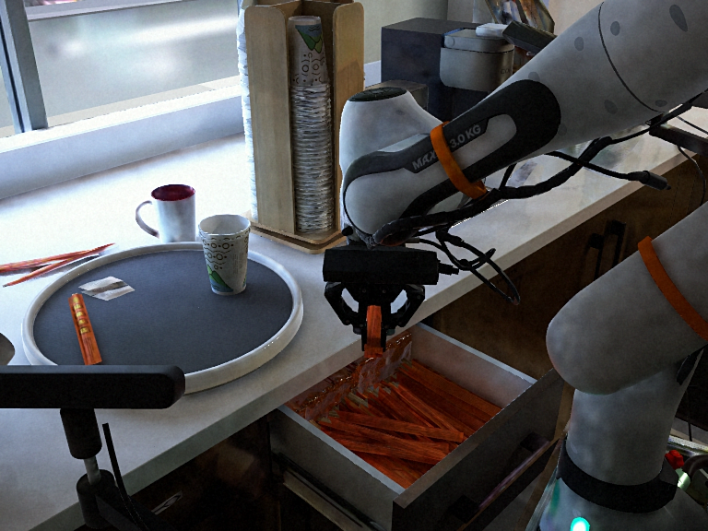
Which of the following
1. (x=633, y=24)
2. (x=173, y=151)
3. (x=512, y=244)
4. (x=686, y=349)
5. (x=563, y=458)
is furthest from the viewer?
(x=173, y=151)

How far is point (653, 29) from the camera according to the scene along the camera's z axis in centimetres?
56.7

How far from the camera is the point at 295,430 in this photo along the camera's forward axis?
112.4cm

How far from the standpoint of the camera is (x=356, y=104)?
818 millimetres

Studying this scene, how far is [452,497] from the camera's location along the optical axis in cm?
103.7

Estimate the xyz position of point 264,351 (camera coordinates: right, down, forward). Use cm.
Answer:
(-13.6, 13.1, 110.9)

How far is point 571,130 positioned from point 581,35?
0.258 ft

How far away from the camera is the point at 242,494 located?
1117 mm

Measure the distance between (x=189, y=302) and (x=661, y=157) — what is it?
1.375m

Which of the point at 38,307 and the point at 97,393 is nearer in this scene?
the point at 97,393

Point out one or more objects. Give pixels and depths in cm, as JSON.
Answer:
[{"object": "reddish-orange stick packet", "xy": [443, 435], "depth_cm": 117.2}, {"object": "cup", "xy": [302, 32], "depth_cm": 129.2}, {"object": "open drawer", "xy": [355, 497], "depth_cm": 107.0}, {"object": "white mug", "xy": [171, 223], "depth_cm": 145.0}]

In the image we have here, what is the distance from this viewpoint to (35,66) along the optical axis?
5.843ft

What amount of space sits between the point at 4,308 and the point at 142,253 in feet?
0.855

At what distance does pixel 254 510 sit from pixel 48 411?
0.349 meters

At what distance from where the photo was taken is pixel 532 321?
1.686 meters

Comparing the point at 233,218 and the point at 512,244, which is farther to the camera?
the point at 512,244

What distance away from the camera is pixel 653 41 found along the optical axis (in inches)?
22.40

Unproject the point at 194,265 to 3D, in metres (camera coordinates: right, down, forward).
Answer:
(-0.299, -0.001, 1.367)
